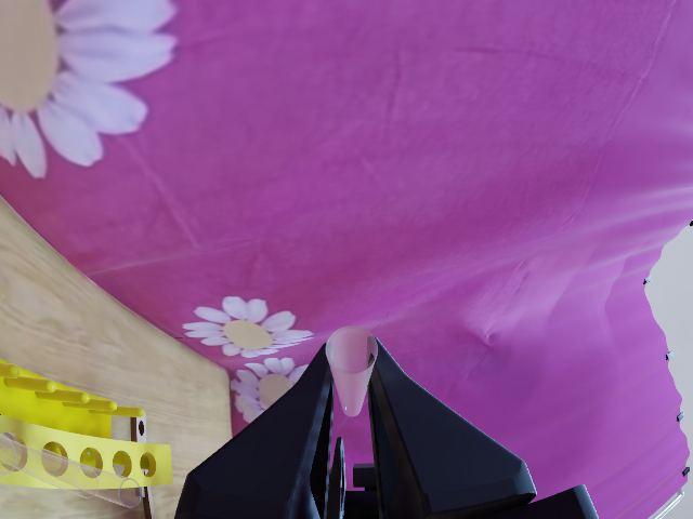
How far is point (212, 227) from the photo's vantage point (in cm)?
21.8

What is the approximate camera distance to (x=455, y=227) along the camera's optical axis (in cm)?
26.8

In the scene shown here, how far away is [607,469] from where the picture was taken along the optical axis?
0.372m

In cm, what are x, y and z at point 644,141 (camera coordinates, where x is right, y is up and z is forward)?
(32.6, 13.0, 20.7)

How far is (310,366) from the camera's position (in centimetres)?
8.8

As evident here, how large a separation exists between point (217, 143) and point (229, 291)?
199 mm

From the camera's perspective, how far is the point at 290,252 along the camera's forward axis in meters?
0.277

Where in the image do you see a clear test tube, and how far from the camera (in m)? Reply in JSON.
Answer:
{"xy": [355, 340], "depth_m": 0.092}

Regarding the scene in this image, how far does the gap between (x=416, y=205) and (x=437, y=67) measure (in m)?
0.122

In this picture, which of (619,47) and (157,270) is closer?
(619,47)

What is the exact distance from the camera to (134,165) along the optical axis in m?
0.149

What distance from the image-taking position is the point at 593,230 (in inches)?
13.18

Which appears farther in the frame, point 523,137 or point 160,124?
point 523,137

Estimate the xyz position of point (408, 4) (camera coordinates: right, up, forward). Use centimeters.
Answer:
(2.8, 11.7, 10.6)

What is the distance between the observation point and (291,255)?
0.281m

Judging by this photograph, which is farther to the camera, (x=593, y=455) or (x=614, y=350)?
(x=614, y=350)

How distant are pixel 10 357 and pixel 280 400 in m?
0.263

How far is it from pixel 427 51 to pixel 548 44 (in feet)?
0.273
